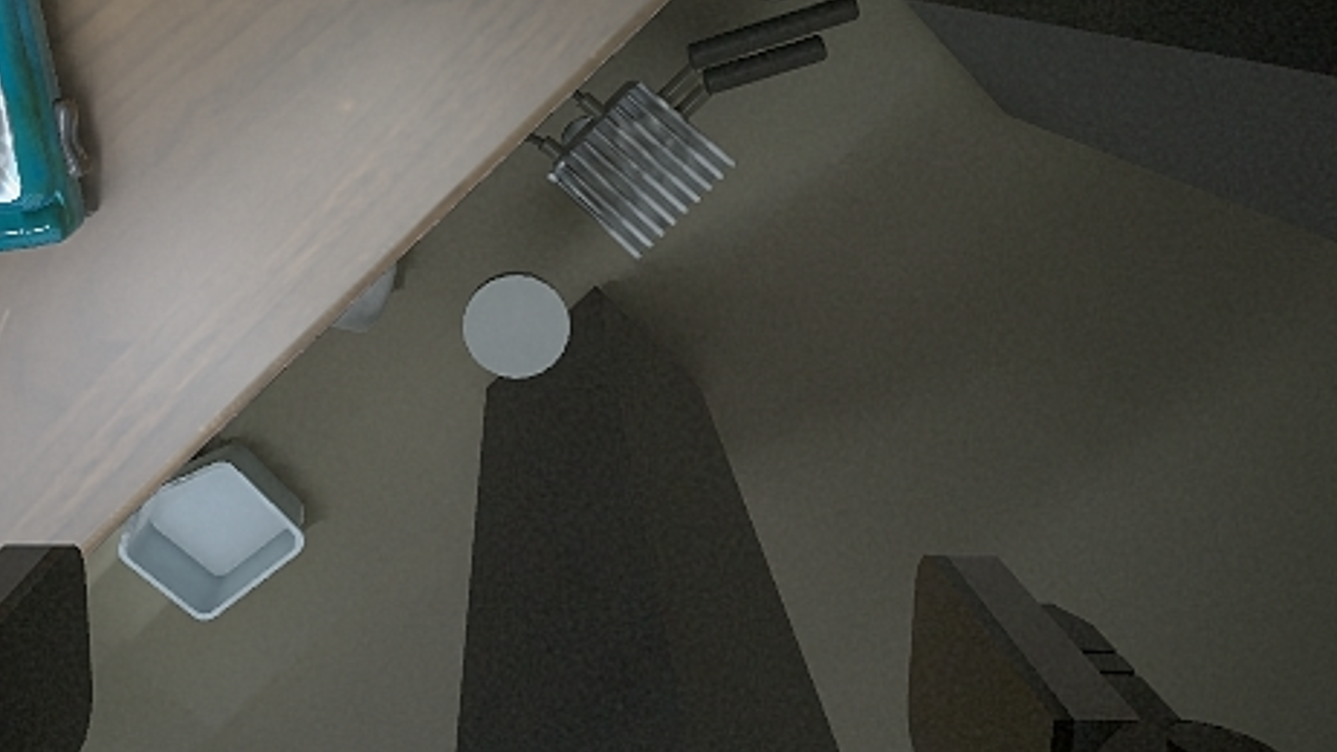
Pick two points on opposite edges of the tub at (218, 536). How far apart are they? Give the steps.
Physical size ≈ 14.5 cm
Edges: (159, 589), (274, 474)
Apparent size = √((274 - 159)² + (589 - 474)²) = 163 px
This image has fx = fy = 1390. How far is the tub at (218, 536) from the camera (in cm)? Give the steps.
Depth = focal length × physical size / apparent size = 1390 × 14.5 / 163 = 123.7 cm
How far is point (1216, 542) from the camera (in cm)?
131.8
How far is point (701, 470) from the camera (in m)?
0.99
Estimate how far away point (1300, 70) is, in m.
0.57
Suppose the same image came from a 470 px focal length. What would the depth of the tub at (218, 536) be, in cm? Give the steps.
Depth = focal length × physical size / apparent size = 470 × 14.5 / 163 = 41.8 cm
